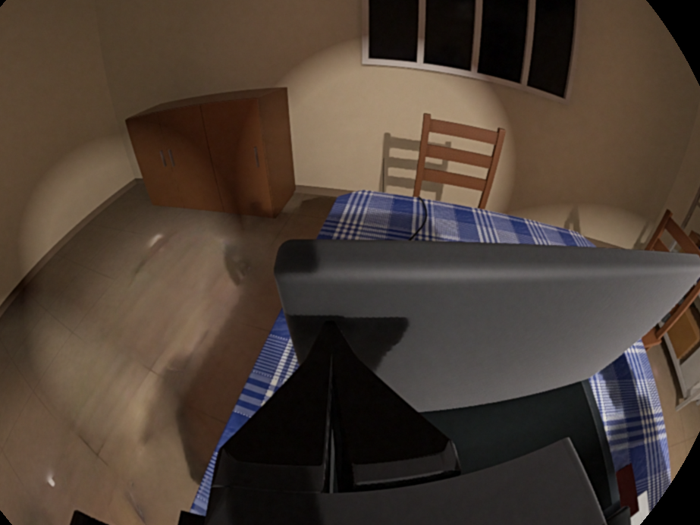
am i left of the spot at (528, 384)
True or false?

true

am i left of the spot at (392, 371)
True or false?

true

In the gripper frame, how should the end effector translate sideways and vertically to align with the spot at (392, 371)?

right by 1.4 inches / down by 1.8 inches

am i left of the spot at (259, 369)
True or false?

false

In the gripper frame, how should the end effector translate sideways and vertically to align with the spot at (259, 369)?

left by 4.2 inches / down by 11.2 inches

